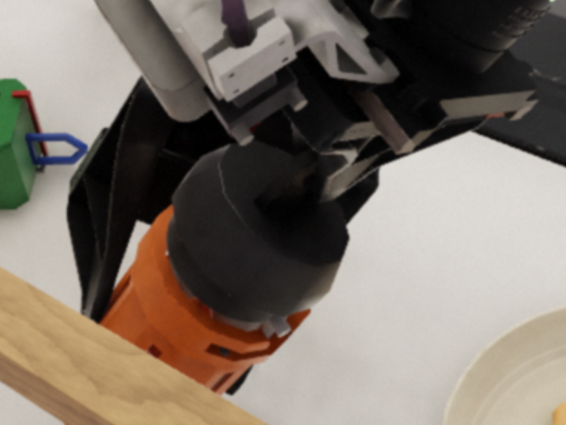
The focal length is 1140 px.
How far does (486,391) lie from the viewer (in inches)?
23.98

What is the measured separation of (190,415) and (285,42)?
87mm

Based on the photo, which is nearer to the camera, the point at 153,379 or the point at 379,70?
the point at 153,379

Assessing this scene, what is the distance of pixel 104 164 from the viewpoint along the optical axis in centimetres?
53.0

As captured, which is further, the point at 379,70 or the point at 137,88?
the point at 137,88

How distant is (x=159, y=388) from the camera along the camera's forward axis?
23.9 cm

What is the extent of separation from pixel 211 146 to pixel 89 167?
0.194 feet

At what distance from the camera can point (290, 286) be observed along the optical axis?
432 mm

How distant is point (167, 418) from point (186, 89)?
0.094 meters

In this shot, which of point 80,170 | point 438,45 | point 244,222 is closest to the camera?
point 438,45

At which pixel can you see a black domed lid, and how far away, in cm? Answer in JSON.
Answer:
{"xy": [238, 237], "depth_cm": 42.2}

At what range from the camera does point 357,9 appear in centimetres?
33.8

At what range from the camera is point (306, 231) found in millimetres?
443

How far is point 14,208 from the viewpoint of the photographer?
73.7 centimetres

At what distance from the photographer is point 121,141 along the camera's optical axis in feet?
1.628

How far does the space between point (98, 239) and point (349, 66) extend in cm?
23.7

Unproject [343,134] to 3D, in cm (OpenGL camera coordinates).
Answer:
(1.8, 2.3, -33.4)

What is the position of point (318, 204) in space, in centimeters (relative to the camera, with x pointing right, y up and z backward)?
(1.4, 0.3, -46.0)
